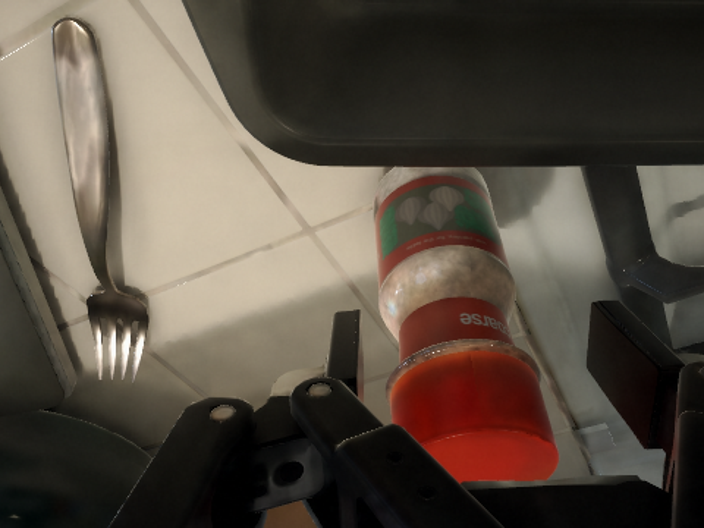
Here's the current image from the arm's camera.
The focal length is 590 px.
- Estimate the camera's range to the surface at x=524, y=363. I need it in centimeters. Roughly is fine. Write numbers in words.
- Sixteen centimetres.
- Which is at less depth: the surface at x=402, y=56 or the fork at x=69, y=50?
- The surface at x=402, y=56.
- Work out whether the red capped spice jar at x=434, y=307 or the surface at x=50, y=247 is the more distant one.
- The surface at x=50, y=247.
- Camera distance of the surface at x=245, y=272, in centimeters? Roughly is fine. Write numbers in words.
- Twenty-six centimetres.
- i need the depth for the surface at x=16, y=3
I need it in centimeters. Roughly is fine. Write numbers in words.
- Eighteen centimetres.
- What's the depth to the surface at x=437, y=33, in centimeters? Roughly is fine. Write numbers in words.
- Fifteen centimetres.
- Please estimate how far the surface at x=544, y=335 lies from the red capped spice jar at x=434, y=307. I need it in centimeters. Roughly is fine. Write numbers in words.
- Sixteen centimetres.
- How much distance lies between the surface at x=245, y=272 and the fork at x=69, y=50, point to point, in centimeters? Roughly is fine. Write numbers in words.
- Eleven centimetres.
